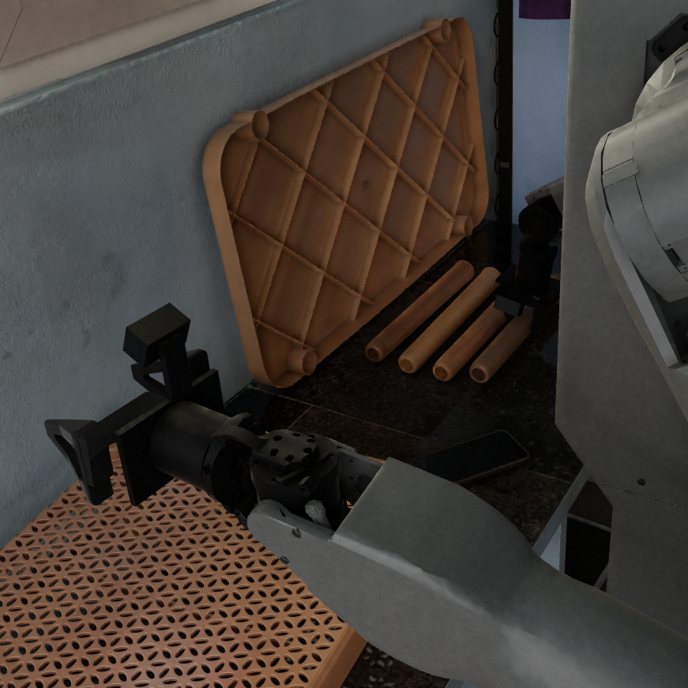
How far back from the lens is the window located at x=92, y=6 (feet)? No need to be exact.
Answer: 4
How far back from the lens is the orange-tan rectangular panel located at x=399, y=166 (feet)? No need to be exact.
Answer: 6
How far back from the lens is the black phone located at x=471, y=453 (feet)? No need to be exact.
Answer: 5
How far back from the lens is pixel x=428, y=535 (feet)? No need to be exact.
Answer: 2
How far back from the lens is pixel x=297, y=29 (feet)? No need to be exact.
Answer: 5
